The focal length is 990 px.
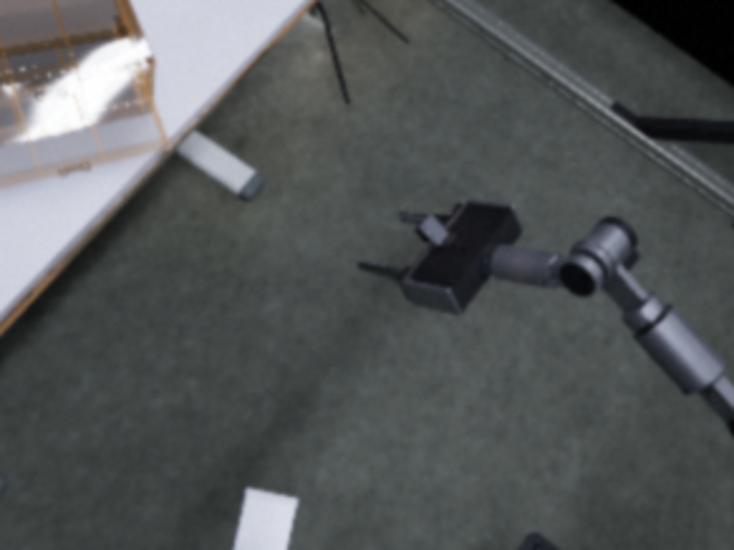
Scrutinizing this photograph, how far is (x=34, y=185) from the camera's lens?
1130mm

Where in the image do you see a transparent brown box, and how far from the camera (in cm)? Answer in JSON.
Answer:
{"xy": [87, 36], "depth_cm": 111.0}

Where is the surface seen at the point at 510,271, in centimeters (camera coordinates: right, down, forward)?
(17.3, -0.5, 119.8)

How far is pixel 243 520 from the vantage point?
0.744 metres

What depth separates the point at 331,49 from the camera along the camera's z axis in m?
2.050

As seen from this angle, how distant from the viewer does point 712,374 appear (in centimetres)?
114.4

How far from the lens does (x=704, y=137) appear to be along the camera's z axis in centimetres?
200.8

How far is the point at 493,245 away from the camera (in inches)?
48.86

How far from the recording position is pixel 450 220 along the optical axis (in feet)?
4.277

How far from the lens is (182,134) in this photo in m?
1.228
